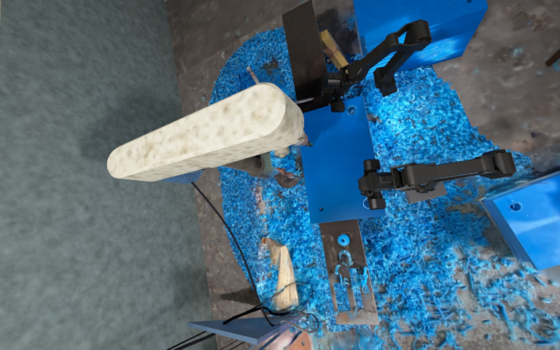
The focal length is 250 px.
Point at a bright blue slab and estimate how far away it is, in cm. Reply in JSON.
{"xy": [447, 46], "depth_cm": 144.4}
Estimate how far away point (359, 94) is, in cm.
172.5
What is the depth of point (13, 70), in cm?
136.9
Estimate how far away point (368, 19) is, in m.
1.371
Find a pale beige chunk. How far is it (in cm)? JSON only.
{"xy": [269, 271], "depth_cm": 169.9}
